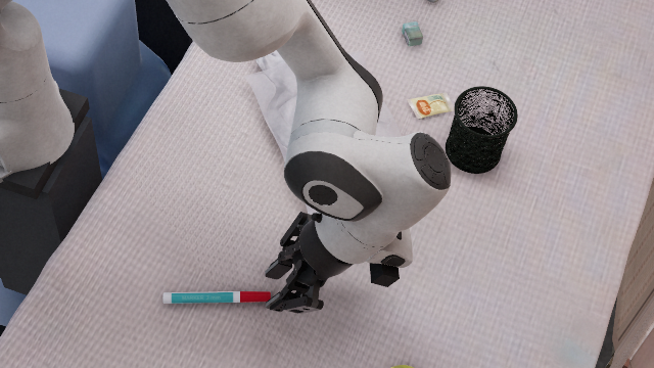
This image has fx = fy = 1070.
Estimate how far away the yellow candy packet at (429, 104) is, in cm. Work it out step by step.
True span: about 6.3 cm
Edges: (412, 109), (450, 100)
Span in the image = sqrt((450 - 412)^2 + (109 - 100)^2) = 39 px
Depth = focal length * true span / span in the image = 1070 * 6.3 / 39 = 172.8 cm
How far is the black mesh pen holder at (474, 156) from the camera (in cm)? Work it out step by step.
True span: about 12.9 cm
Edges: (460, 169), (496, 89)
Span in the image = sqrt((496 - 460)^2 + (169 - 89)^2) = 88 px
Depth = focal length * true span / span in the image = 1070 * 12.9 / 88 = 156.9 cm
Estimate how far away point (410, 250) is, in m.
1.310
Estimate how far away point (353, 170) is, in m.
1.151
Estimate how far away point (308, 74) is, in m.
1.208
